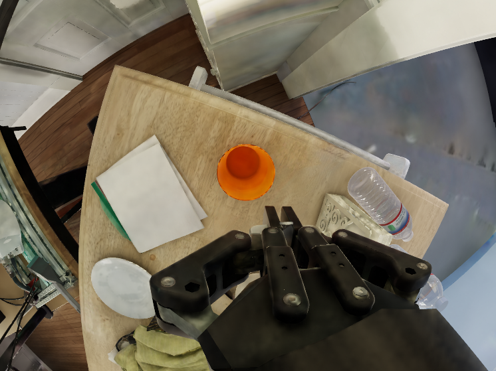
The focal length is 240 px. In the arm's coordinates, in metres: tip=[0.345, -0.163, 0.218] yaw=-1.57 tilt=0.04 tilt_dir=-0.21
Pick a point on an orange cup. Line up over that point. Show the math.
Orange cup: pixel (243, 174)
Going straight down, the gripper lands at: (250, 162)
Offset right in the image ≈ -0.012 m
Offset up in the image ≈ -0.021 m
Image right, in the arm's axes = (cos(yaw), sin(yaw)) = (cos(-1.57), sin(-1.57)) = (0.001, -1.000)
Image up, in the arm's axes = (-sin(yaw), cos(yaw)) = (1.000, 0.001)
Move = offset right × image right + offset up × image up = -0.012 × (0.001, -1.000) + (-0.021) × (1.000, 0.001) = (-0.021, 0.012) m
Goal = tip + move = (0.345, -0.163) + (-0.021, 0.012) = (0.324, -0.151) m
Distance to move = √((-0.021)² + 0.012²) = 0.024 m
Lined up already (within 0.02 m)? 0.024 ≥ 0.02, so no
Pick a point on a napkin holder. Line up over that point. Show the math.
Napkin holder: pixel (377, 235)
Going straight down, the gripper lands at: (250, 162)
Offset right in the image ≈ 0.148 m
Offset up in the image ≈ -0.057 m
Image right, in the arm's axes = (cos(yaw), sin(yaw)) = (cos(-1.57), sin(-1.57)) = (0.001, -1.000)
Image up, in the arm's axes = (-sin(yaw), cos(yaw)) = (1.000, 0.001)
Move = offset right × image right + offset up × image up = 0.148 × (0.001, -1.000) + (-0.057) × (1.000, 0.001) = (-0.057, -0.148) m
Goal = tip + move = (0.345, -0.163) + (-0.057, -0.148) = (0.288, -0.311) m
Distance to move = √((-0.057)² + (-0.148)²) = 0.159 m
Lined up already (within 0.02 m)? 0.159 ≥ 0.02, so no
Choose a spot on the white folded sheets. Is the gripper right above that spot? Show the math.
White folded sheets: pixel (156, 182)
Going straight down, the gripper lands at: (250, 162)
Offset right in the image ≈ -0.160 m
Offset up in the image ≈ -0.038 m
Image right, in the arm's axes = (cos(yaw), sin(yaw)) = (cos(-1.57), sin(-1.57)) = (0.001, -1.000)
Image up, in the arm's axes = (-sin(yaw), cos(yaw)) = (1.000, 0.001)
Move = offset right × image right + offset up × image up = -0.160 × (0.001, -1.000) + (-0.038) × (1.000, 0.001) = (-0.038, 0.160) m
Goal = tip + move = (0.345, -0.163) + (-0.038, 0.160) = (0.307, -0.003) m
Distance to move = √((-0.038)² + 0.160²) = 0.164 m
Lined up (within 0.02 m)? 0.164 ≥ 0.02, so no
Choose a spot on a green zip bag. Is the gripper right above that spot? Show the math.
Green zip bag: pixel (108, 206)
Going straight down, the gripper lands at: (250, 162)
Offset right in the image ≈ -0.264 m
Offset up in the image ≈ -0.090 m
Image right, in the arm's axes = (cos(yaw), sin(yaw)) = (cos(-1.57), sin(-1.57)) = (0.001, -1.000)
Image up, in the arm's axes = (-sin(yaw), cos(yaw)) = (1.000, 0.001)
Move = offset right × image right + offset up × image up = -0.264 × (0.001, -1.000) + (-0.090) × (1.000, 0.001) = (-0.090, 0.264) m
Goal = tip + move = (0.345, -0.163) + (-0.090, 0.264) = (0.255, 0.101) m
Distance to move = √((-0.090)² + 0.264²) = 0.279 m
Lined up (within 0.02 m)? 0.279 ≥ 0.02, so no
